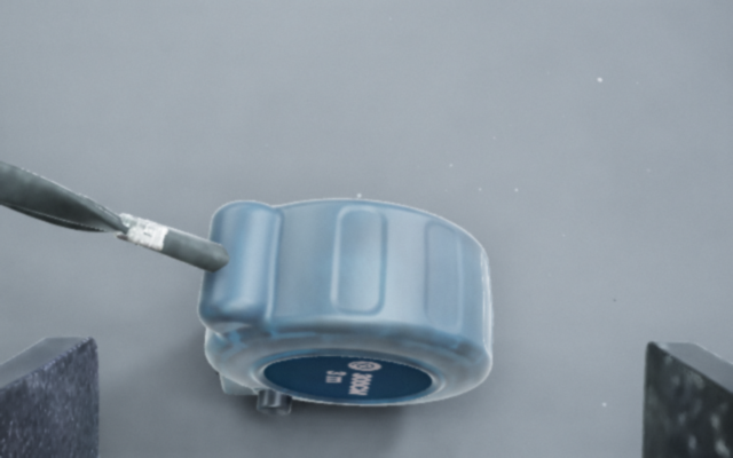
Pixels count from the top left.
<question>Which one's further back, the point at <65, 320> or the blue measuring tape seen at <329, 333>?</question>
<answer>Measured from the camera, the farther of the point at <65, 320> and the blue measuring tape seen at <329, 333> is the point at <65, 320>.</answer>
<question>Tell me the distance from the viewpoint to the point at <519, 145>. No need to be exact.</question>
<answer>The image puts the point at <519, 145> at a depth of 9in.</answer>
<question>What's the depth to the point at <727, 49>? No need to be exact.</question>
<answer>Along the camera's viewing axis, the point at <727, 49> is 10in out.</answer>
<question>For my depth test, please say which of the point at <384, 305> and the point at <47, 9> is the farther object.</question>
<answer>From the camera's viewpoint, the farther of the point at <384, 305> and the point at <47, 9> is the point at <47, 9>.</answer>
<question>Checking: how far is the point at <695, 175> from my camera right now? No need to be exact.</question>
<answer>The camera's distance to the point at <695, 175> comes out to 9in.</answer>
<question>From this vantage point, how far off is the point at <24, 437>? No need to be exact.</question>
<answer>The camera depth at the point at <24, 437> is 4in.</answer>
